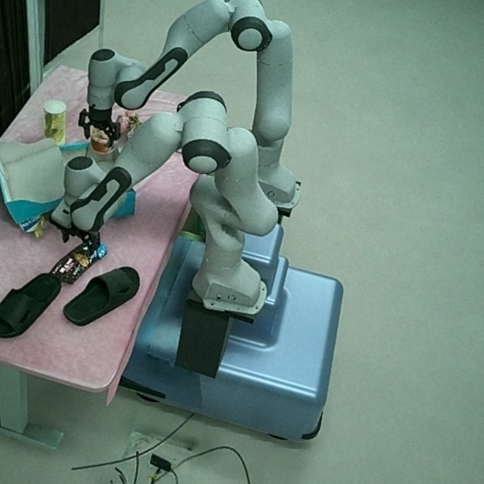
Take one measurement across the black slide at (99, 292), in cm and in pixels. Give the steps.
Real size ≈ 11.2 cm
Edge pixels: (91, 278), (111, 311)
Apparent size = √((111 - 91)² + (311 - 278)²) = 39 px
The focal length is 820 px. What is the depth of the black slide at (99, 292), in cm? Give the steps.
Depth = focal length × real size / apparent size = 820 × 11.2 / 39 = 235.5 cm
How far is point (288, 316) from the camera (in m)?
2.888
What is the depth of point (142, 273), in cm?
250.2
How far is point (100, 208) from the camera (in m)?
2.113
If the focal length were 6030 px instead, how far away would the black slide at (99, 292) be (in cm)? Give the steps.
Depth = focal length × real size / apparent size = 6030 × 11.2 / 39 = 1731.7 cm
